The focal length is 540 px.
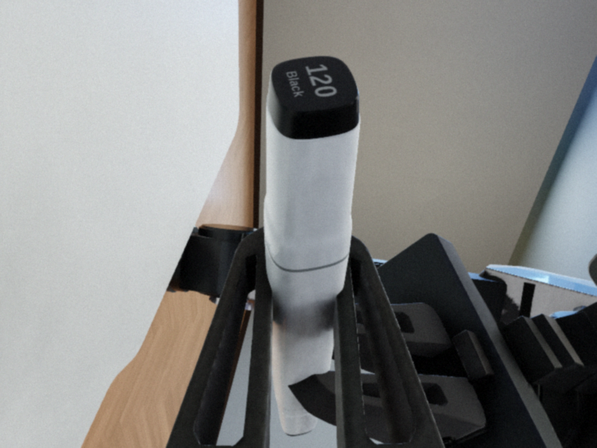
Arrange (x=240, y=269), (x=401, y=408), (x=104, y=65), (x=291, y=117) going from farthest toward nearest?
1. (x=104, y=65)
2. (x=240, y=269)
3. (x=401, y=408)
4. (x=291, y=117)

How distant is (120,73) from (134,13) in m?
0.044

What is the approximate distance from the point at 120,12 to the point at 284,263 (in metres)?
0.293

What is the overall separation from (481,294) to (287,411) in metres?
0.376

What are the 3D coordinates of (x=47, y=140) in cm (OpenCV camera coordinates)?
(-12.5, -4.1, 26.9)

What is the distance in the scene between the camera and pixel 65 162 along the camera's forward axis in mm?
290

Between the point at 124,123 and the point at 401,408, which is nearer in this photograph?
the point at 401,408

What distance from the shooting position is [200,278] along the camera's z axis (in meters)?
0.585

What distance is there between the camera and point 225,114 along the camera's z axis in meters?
0.662

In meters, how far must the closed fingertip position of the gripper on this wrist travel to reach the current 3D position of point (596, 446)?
0.180

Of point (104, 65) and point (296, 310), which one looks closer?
point (296, 310)

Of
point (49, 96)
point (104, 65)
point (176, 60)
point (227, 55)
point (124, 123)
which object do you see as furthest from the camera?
point (227, 55)

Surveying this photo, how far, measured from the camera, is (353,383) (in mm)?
92

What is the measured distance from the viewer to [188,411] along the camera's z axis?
87 mm

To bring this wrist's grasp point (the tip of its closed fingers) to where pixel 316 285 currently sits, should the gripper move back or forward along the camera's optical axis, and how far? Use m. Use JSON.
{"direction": "back", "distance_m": 0.025}

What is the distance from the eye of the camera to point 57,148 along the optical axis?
0.281 metres

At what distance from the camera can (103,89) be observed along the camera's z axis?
324mm

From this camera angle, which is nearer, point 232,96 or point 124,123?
point 124,123

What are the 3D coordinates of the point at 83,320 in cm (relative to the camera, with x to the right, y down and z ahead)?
(-13.4, 6.0, 33.8)

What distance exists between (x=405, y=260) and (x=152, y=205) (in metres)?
0.271

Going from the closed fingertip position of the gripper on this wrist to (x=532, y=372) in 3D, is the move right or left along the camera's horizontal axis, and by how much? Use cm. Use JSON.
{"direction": "right", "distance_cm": 8.2}

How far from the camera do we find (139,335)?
1.470ft

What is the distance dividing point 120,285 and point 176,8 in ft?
0.729

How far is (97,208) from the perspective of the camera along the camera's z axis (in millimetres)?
337

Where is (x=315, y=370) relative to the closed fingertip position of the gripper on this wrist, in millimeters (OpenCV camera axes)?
(3, 32, 11)

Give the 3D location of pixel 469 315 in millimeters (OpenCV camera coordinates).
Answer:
(63, 33, 198)

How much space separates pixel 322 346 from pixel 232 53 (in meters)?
0.586
